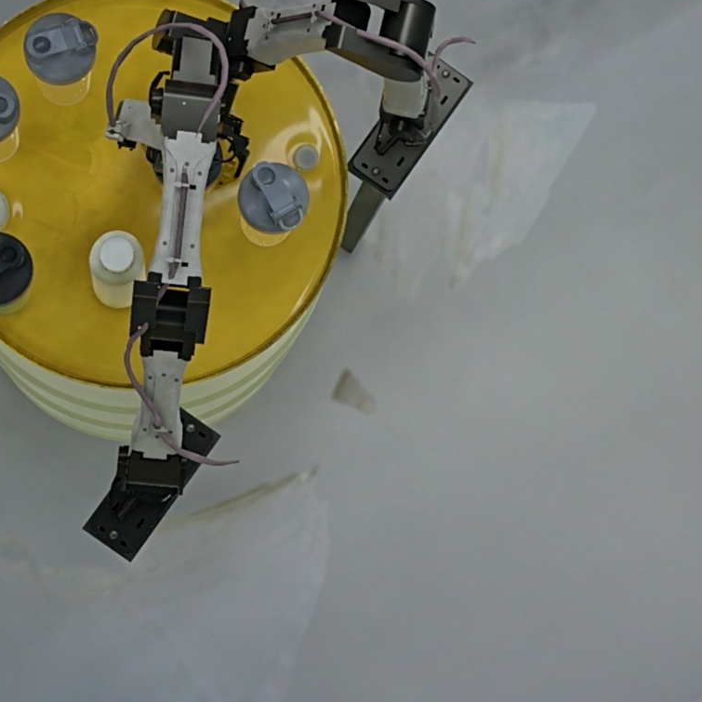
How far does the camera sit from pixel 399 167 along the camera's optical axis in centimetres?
269.0

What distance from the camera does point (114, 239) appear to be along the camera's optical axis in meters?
2.42

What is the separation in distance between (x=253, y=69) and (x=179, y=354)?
0.41 metres

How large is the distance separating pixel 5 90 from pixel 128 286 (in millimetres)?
298

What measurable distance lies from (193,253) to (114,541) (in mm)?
523

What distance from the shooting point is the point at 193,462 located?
260.8 centimetres

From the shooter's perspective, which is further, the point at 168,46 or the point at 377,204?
the point at 377,204

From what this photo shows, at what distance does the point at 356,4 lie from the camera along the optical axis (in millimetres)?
2330

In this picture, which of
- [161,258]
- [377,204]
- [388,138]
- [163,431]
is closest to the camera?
[161,258]

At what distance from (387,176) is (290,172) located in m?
0.22

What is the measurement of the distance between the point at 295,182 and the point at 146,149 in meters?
0.20

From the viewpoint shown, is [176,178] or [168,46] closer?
[176,178]

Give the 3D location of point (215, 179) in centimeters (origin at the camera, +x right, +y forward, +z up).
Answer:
(-17.9, 253.4, 22.6)

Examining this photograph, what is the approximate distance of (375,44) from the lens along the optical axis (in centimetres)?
229.4

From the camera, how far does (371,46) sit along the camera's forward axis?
2293 mm

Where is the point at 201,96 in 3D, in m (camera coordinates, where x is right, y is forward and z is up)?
(-0.175, 2.244, 0.298)

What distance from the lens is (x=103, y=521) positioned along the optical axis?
8.482 ft

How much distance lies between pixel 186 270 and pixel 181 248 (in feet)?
0.08

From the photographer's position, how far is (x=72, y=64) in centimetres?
249.9

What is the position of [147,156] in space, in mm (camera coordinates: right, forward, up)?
(-267, 2523, 255)

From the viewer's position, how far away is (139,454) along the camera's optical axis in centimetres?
245.0

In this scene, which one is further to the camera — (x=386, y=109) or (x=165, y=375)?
(x=386, y=109)

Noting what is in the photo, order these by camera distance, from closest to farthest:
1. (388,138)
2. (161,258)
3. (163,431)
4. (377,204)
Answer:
(161,258) < (163,431) < (388,138) < (377,204)
